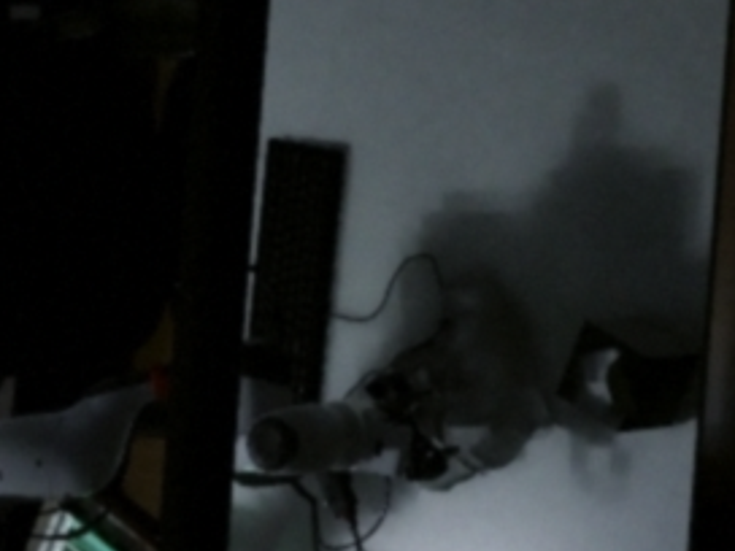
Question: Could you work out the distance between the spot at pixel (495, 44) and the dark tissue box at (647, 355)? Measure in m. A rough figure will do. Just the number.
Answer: 0.5

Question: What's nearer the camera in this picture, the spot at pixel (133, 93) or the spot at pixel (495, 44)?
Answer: spot at pixel (495, 44)

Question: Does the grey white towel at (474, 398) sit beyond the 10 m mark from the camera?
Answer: no

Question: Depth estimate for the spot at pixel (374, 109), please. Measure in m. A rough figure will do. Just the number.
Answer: 4.4

